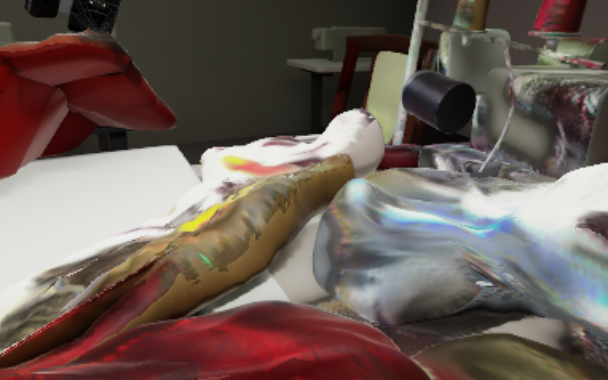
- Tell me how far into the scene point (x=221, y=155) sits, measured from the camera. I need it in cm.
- 75.3 centimetres
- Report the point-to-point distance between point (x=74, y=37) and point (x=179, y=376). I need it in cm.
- 54.4 centimetres
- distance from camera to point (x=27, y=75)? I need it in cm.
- 64.2 centimetres
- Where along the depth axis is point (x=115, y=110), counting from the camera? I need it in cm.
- 86.4 centimetres
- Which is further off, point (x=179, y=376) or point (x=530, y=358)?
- Point (x=530, y=358)
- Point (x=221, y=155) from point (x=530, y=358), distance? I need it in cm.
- 55.2 centimetres
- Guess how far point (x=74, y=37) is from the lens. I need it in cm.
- 63.7 centimetres
